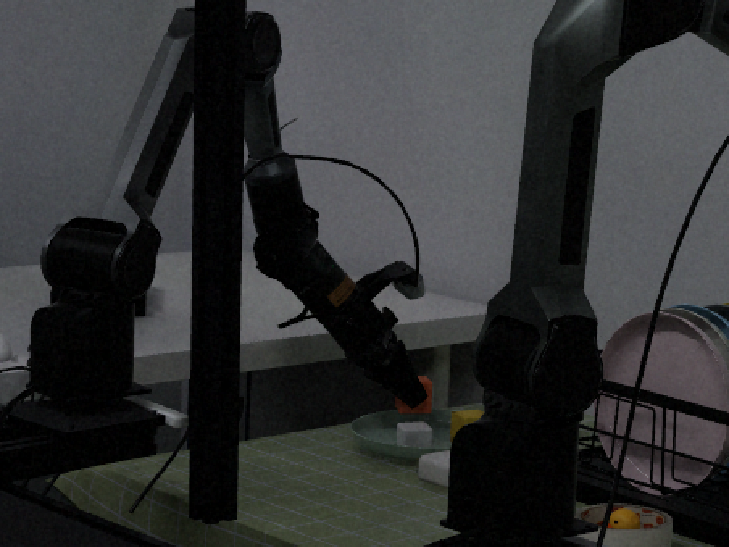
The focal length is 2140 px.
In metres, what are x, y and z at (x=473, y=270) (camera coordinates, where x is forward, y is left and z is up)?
(2.732, -0.139, 0.004)

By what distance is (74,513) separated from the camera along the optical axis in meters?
1.835

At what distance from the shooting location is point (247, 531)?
2043 millimetres

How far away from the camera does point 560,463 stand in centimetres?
157.6

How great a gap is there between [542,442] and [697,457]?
1.896 ft

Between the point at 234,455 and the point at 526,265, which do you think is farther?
the point at 234,455

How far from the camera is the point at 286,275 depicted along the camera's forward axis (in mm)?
2303

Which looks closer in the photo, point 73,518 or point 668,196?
point 73,518

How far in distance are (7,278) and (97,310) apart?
852 mm

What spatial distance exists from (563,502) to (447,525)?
0.293 ft

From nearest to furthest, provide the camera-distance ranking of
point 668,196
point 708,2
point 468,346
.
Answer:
1. point 708,2
2. point 668,196
3. point 468,346

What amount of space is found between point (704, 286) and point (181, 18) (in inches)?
26.95

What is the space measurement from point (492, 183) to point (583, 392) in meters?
1.144

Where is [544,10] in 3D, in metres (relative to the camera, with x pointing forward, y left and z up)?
(2.590, -0.217, 0.317)

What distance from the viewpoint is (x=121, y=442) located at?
201.8cm

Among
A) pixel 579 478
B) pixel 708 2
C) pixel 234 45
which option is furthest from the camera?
pixel 579 478

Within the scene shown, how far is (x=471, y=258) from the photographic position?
2.732 meters

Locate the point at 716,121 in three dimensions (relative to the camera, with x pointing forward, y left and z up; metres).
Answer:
(2.388, -0.393, 0.169)

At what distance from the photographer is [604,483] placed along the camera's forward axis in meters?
2.170

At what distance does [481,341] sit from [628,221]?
0.929 meters

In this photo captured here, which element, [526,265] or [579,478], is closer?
[526,265]

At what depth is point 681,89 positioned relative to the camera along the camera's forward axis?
2.426 m

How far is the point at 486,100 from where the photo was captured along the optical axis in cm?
268.5
